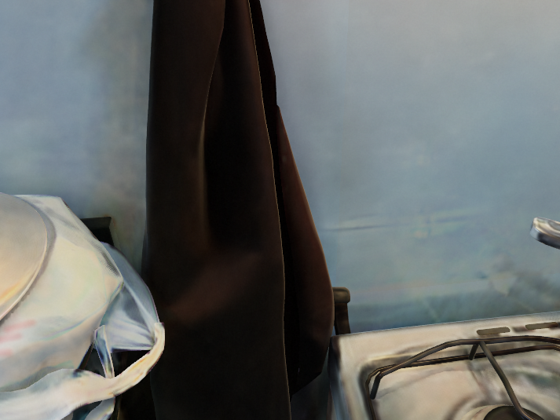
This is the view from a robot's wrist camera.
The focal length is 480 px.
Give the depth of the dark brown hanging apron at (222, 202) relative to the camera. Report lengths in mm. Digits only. 409
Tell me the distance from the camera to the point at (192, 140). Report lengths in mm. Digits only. 347
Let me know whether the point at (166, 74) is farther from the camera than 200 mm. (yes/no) Yes.
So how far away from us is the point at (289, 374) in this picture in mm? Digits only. 549
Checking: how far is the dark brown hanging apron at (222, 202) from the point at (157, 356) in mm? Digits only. 134
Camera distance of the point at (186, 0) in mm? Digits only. 311
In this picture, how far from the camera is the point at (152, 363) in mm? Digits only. 344
